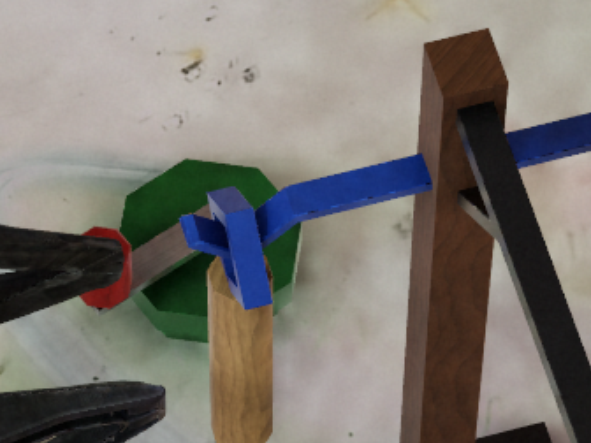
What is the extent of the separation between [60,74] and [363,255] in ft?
0.414

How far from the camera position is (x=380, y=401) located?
1.454m

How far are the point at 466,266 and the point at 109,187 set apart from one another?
0.286 meters

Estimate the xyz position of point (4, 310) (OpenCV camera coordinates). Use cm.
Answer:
(-8.3, 2.5, 125.1)

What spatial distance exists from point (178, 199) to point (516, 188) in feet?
1.072

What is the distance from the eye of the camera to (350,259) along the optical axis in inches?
58.35

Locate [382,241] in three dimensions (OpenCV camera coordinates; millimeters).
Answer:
(29, 7, 1486)

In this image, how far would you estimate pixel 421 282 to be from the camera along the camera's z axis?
4.100 ft

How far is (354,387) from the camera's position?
1.457 metres

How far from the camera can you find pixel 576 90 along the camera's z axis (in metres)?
1.517

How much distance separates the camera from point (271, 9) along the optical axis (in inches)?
60.37

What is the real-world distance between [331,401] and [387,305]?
0.041 meters

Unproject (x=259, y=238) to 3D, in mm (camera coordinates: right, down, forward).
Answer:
(-10, 5, 1193)

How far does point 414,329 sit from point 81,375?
20.8cm

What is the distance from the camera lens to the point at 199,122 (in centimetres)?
150.9

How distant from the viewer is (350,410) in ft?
4.765

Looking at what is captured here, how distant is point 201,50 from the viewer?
152.4 cm

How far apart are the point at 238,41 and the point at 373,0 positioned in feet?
0.164
